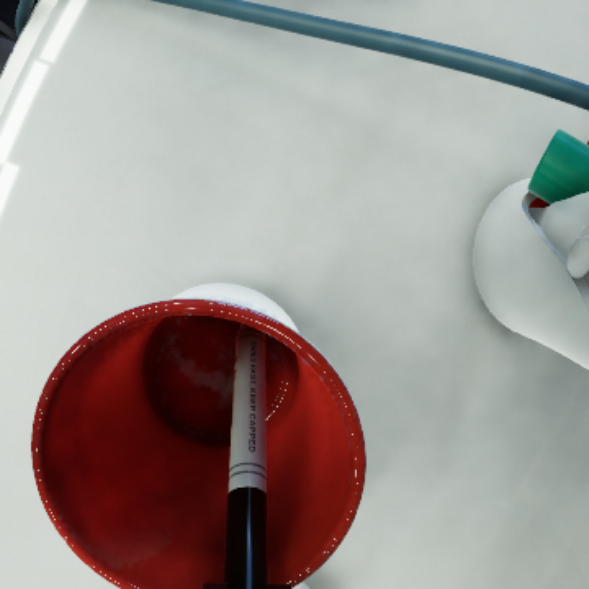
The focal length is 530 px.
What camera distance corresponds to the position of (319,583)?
253 millimetres

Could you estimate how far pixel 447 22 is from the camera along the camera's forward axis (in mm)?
224

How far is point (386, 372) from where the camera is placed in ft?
0.791

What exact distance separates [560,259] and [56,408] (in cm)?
15.7

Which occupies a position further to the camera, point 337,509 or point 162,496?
point 162,496

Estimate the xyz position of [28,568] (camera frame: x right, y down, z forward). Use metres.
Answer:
(-0.150, 0.152, 0.241)

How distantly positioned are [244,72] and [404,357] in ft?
0.488

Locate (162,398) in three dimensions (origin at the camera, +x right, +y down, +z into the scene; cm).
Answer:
(-5.9, 4.6, 22.9)

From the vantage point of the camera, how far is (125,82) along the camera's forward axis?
0.714ft

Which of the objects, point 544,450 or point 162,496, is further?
point 544,450

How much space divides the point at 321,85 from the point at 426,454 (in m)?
0.181

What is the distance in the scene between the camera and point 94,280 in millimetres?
227

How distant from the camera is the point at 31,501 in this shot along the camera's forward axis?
236mm

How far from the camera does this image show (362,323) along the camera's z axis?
0.780ft

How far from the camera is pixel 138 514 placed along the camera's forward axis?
15.8 cm

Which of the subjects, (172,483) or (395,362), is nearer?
(172,483)

